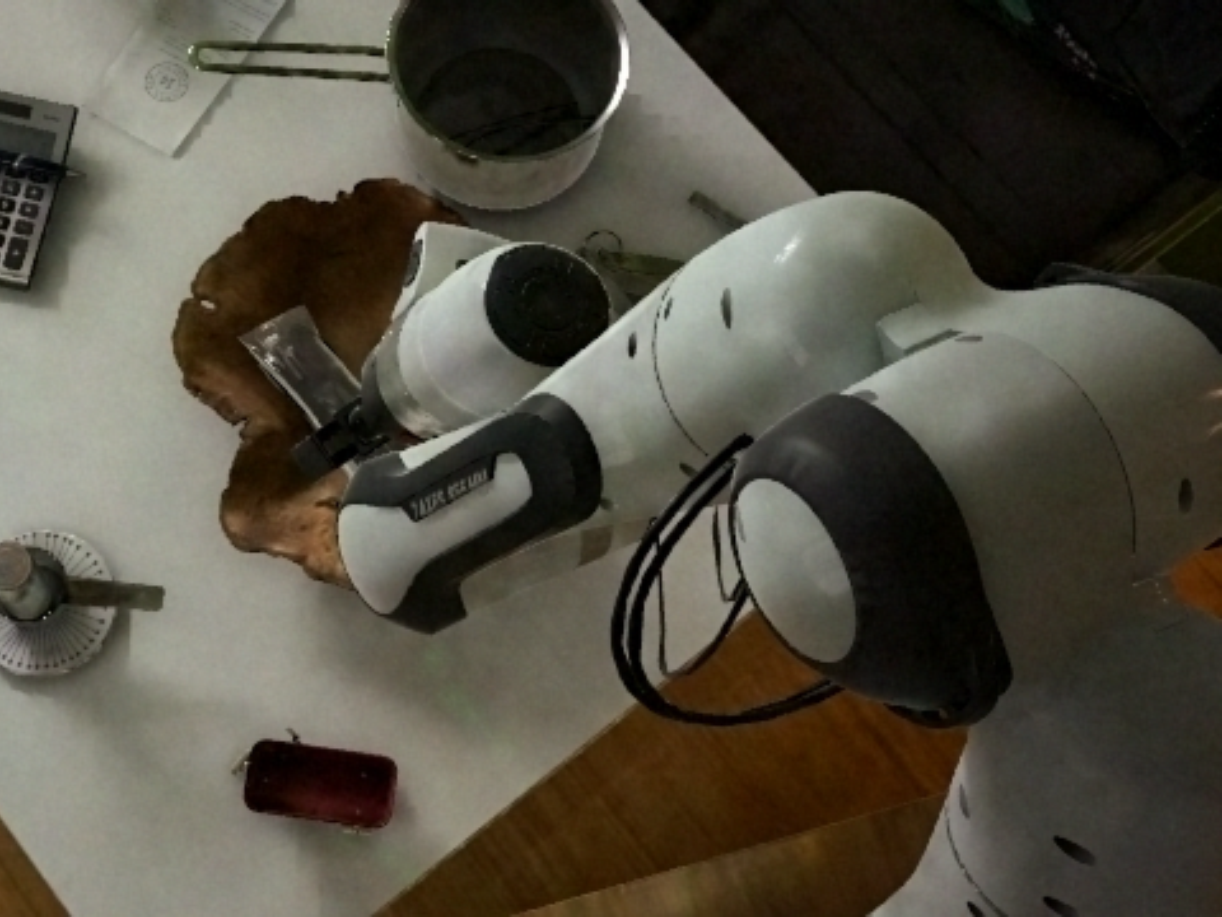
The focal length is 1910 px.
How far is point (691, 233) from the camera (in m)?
1.44
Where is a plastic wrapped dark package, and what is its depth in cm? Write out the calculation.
Location: (294, 360)
Endpoints: (275, 385), (328, 346)
Size in pixels = √((328 - 275)² + (385 - 346)²) = 66 px
True size ≈ 4.7 cm
Distance from the camera = focal length × true size / size in pixels = 1910 × 4.7 / 66 = 136.0 cm
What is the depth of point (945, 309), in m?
0.72
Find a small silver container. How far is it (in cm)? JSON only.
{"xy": [62, 584], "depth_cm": 133.4}
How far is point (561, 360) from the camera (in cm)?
98.9
